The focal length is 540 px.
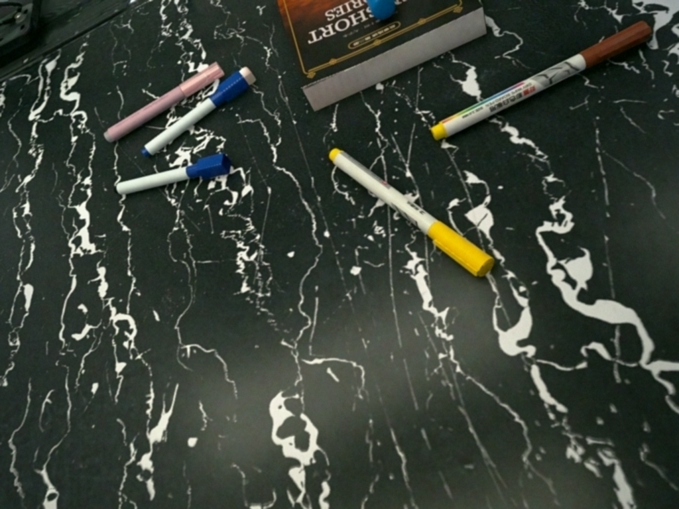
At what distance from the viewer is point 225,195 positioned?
0.40m

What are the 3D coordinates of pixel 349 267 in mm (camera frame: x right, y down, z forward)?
(6, 8, 327)

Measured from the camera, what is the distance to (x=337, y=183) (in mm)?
364

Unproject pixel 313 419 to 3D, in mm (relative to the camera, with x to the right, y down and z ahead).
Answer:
(-14, 88, 287)

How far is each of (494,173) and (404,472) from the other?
0.584ft

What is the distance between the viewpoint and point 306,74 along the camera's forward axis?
1.290ft

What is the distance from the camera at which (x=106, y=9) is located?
631mm

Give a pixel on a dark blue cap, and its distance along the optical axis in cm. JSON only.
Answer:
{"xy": [221, 163], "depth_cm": 39.8}

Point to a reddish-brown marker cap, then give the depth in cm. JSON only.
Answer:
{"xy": [639, 29], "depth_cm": 32.3}

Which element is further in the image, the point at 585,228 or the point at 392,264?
the point at 392,264

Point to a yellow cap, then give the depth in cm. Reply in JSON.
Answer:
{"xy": [484, 264], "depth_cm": 28.6}

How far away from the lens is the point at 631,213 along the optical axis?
0.921 feet

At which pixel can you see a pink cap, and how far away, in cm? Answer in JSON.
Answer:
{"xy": [204, 78], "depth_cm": 46.5}

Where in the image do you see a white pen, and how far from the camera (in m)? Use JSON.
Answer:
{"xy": [473, 117], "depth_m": 0.339}

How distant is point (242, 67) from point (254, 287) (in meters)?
0.23

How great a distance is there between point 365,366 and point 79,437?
0.19 meters

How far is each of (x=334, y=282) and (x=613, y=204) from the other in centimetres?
16.1

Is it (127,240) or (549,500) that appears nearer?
(549,500)

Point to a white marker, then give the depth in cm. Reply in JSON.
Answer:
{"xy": [153, 148], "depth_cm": 44.7}

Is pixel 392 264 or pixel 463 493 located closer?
pixel 463 493

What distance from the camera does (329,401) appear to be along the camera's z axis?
0.29 m

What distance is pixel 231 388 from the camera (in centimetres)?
31.4

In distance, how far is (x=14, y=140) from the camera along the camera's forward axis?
1.806 feet
